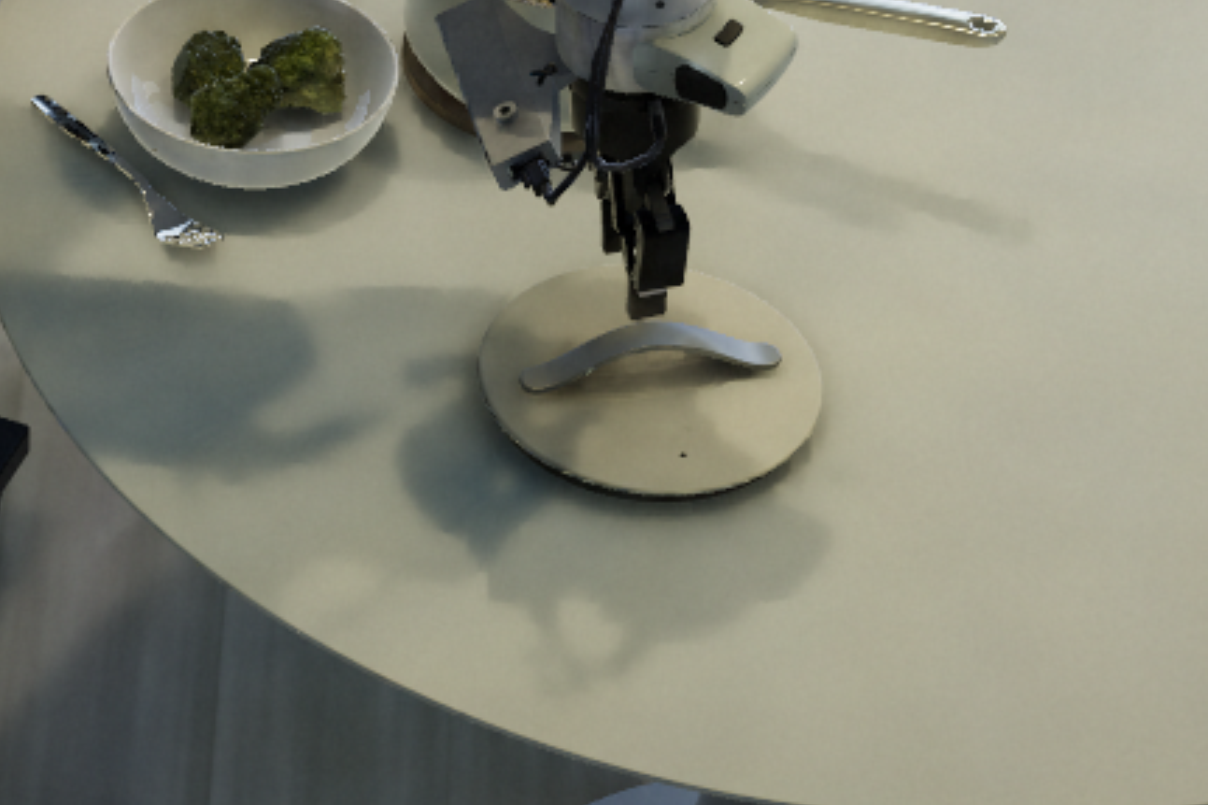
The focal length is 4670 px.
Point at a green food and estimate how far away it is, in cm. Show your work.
Pixel: (309, 71)
Edges: (288, 34), (308, 106)
Size in the image = sqrt((308 - 288)^2 + (106 - 34)^2) = 75 px
Actual size ≈ 4.6 cm
Depth = focal length * actual size / size in the image = 4670 * 4.6 / 75 = 286.4 cm
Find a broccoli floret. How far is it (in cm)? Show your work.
Pixel: (236, 113)
Edges: (190, 128), (283, 95)
Size in the image = sqrt((283 - 190)^2 + (128 - 95)^2) = 99 px
Actual size ≈ 6.1 cm
Depth = focal length * actual size / size in the image = 4670 * 6.1 / 99 = 287.7 cm
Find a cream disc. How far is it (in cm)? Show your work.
Pixel: (595, 371)
Edges: (476, 370), (821, 398)
Size in the image = sqrt((821 - 476)^2 + (398 - 370)^2) = 346 px
Actual size ≈ 20.2 cm
Depth = focal length * actual size / size in the image = 4670 * 20.2 / 346 = 272.6 cm
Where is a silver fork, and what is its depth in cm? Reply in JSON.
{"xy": [175, 228], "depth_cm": 281.8}
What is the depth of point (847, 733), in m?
2.537
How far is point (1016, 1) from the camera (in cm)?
306.7
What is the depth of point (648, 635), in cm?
258.4
